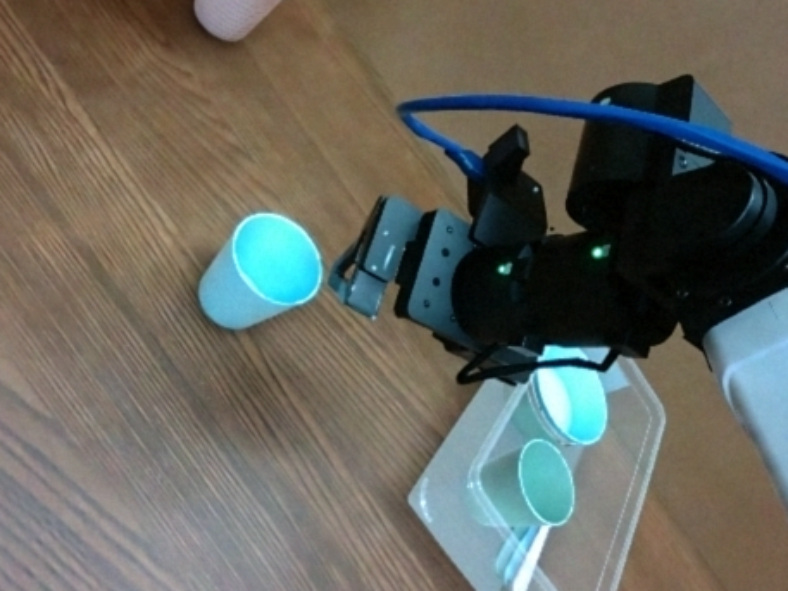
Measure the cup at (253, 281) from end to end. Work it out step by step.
Physical size ≈ 10.1 cm
Opposite edges: (214, 321), (303, 232)
Apparent size = √((303 − 214)² + (321 − 232)²) = 126 px
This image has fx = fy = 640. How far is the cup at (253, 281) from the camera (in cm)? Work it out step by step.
Depth = focal length × physical size / apparent size = 640 × 10.1 / 126 = 51.3 cm
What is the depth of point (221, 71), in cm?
63.7
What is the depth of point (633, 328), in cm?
27.4
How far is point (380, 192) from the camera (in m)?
0.724
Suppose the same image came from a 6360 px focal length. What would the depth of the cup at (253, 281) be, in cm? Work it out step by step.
Depth = focal length × physical size / apparent size = 6360 × 10.1 / 126 = 509.8 cm
